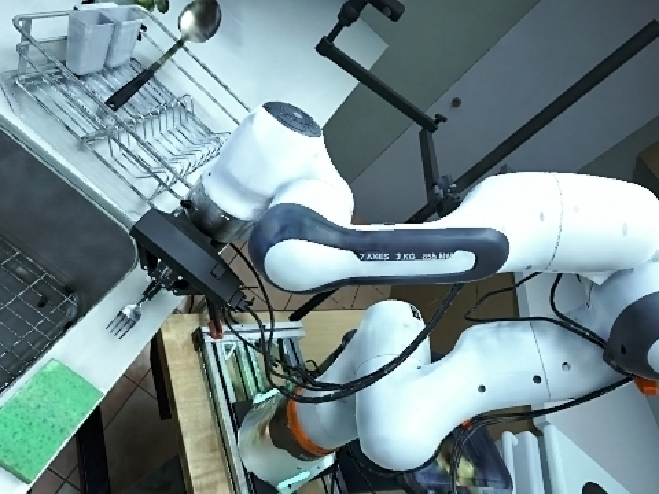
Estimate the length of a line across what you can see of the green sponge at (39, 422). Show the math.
Real span ≈ 7.5 cm
Endpoints: (9, 398), (63, 441)
Span in the image = sqrt((63 - 9)^2 + (441 - 398)^2) = 69 px
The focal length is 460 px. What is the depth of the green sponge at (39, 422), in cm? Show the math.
Distance = focal length * real span / span in the image = 460 * 7.5 / 69 = 50.0 cm
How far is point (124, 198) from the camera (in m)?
0.777
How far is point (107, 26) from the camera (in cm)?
80.2
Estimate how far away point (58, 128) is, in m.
0.776
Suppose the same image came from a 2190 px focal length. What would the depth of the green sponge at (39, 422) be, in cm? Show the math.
Distance = focal length * real span / span in the image = 2190 * 7.5 / 69 = 238.0 cm
